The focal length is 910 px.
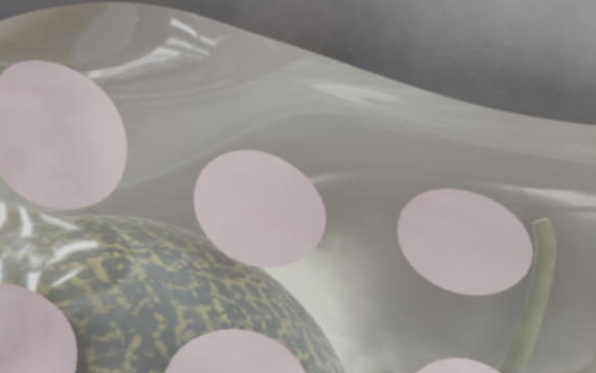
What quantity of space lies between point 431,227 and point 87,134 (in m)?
0.070

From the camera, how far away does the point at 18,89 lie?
153mm

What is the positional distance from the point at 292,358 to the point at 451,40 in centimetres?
11.5

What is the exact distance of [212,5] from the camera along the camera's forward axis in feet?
0.782

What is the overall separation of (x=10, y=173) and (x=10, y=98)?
1.3 cm

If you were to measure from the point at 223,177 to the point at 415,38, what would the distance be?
0.287 feet

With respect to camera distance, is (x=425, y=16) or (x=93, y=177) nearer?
(x=93, y=177)

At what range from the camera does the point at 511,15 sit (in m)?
0.242

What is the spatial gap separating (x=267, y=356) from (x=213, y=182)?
37 mm

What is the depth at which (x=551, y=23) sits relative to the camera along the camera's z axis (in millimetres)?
243

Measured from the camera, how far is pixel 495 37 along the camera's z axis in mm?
243

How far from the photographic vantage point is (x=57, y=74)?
0.528ft

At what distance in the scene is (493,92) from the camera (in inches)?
9.74

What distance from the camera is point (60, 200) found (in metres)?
0.156

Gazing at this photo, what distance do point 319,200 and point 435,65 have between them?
0.260 feet

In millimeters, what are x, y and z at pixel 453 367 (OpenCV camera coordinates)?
(28, 33, 164)

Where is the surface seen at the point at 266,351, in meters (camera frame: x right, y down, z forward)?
(-0.006, 0.029, 0.160)

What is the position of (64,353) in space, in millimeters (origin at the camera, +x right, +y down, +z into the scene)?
(-40, 29, 154)

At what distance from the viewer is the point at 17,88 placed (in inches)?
6.03
